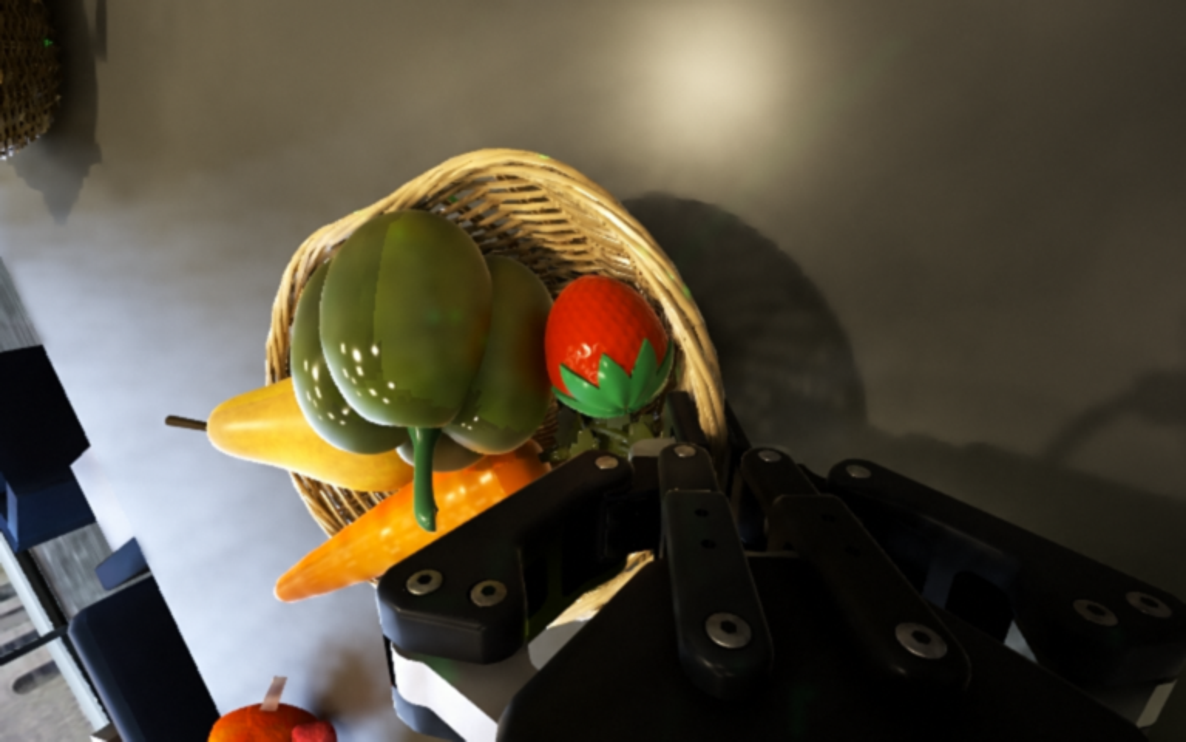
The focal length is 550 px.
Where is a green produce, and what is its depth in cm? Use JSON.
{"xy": [408, 364], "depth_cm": 15.6}
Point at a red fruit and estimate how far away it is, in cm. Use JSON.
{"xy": [609, 356], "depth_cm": 17.1}
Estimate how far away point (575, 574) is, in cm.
12.3
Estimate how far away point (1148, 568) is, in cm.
16.3
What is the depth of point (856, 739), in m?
0.07
